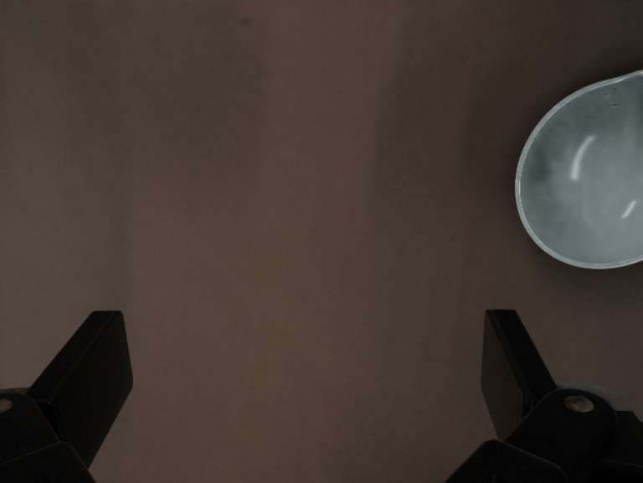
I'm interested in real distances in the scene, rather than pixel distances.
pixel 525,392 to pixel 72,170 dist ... 0.193 m
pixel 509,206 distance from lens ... 0.249 m
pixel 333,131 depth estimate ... 0.239 m
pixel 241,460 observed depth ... 0.292 m
